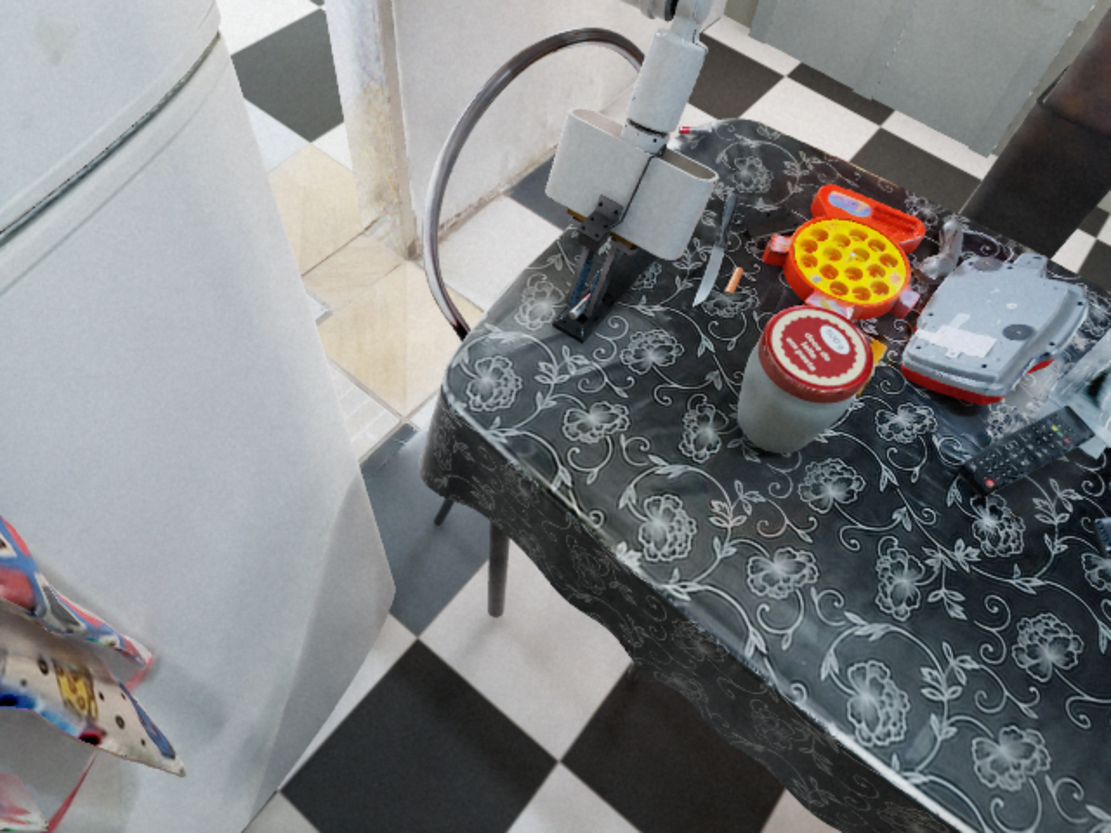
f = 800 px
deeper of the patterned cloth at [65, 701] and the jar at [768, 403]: The jar
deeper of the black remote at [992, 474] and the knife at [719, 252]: The knife
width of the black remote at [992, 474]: 4 centimetres
